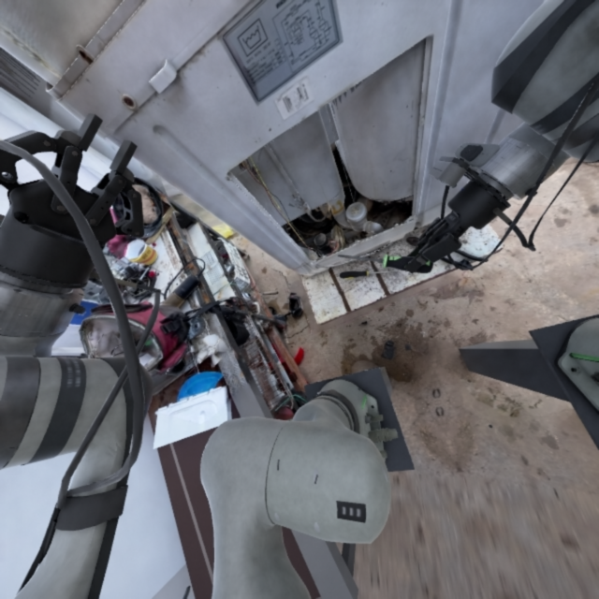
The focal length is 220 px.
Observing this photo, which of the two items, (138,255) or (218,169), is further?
(138,255)

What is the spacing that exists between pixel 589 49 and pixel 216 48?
1.152 ft

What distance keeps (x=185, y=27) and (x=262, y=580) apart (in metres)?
0.547

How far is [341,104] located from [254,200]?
0.221 meters

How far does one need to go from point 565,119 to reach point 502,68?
3.42 inches

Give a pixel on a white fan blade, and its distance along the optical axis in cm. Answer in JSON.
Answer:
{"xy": [200, 358], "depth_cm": 86.8}

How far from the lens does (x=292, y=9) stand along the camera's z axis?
216mm

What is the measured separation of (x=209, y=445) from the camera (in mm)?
304

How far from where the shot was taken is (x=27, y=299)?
8.47 inches

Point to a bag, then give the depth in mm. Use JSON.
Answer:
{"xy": [159, 343], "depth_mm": 767}

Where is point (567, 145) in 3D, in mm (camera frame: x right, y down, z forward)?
(309, -177, 252)

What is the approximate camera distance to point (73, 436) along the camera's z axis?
0.687ft

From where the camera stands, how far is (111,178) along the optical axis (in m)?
0.255

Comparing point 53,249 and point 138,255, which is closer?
point 53,249

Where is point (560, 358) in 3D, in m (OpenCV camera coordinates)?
(0.532, 0.121, 0.446)

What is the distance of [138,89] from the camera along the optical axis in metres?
0.242

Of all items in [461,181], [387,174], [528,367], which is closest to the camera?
[387,174]

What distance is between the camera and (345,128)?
42.1cm

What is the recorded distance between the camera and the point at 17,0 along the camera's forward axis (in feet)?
0.611
